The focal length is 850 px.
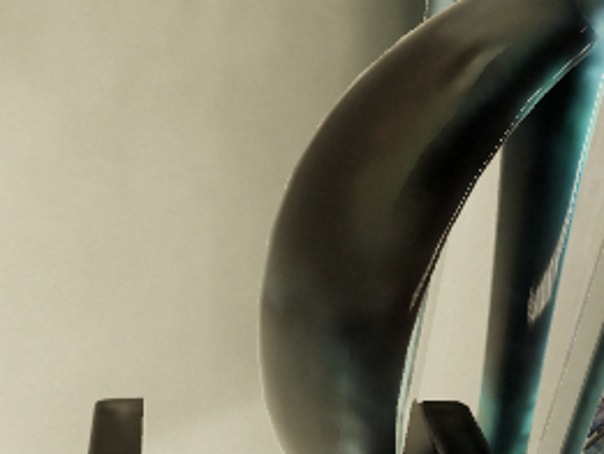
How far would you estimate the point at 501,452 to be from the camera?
0.121m

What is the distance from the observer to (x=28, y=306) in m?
0.212

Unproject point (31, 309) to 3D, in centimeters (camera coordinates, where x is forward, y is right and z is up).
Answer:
(21.3, -7.1, -2.1)

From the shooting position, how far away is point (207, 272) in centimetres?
26.3

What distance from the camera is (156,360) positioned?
258 mm

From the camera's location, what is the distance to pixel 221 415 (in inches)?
11.58

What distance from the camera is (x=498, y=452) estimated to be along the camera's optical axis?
121mm

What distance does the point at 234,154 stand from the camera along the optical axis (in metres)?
0.254

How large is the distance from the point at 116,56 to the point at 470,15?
122 millimetres

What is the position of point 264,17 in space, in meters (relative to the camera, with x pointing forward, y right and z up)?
(0.245, -0.011, 0.057)

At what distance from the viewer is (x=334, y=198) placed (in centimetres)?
10.9

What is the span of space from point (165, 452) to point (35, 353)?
0.076m

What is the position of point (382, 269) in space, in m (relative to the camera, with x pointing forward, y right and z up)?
(0.104, 0.009, -0.005)

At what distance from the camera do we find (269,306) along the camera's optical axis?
4.80 inches
